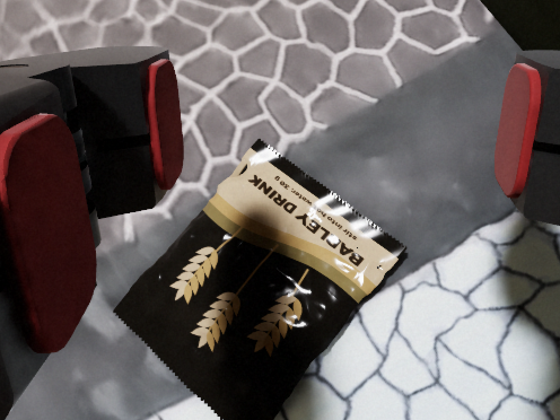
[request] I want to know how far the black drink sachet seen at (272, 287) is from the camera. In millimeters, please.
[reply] 248 millimeters
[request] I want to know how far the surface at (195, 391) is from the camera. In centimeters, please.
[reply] 25.0 centimeters
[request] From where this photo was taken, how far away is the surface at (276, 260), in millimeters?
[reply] 251 millimeters
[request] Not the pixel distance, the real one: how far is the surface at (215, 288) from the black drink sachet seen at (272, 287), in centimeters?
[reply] 3.0 centimeters
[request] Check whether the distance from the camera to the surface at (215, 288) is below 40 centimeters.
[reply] yep
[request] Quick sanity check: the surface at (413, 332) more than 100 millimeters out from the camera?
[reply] yep
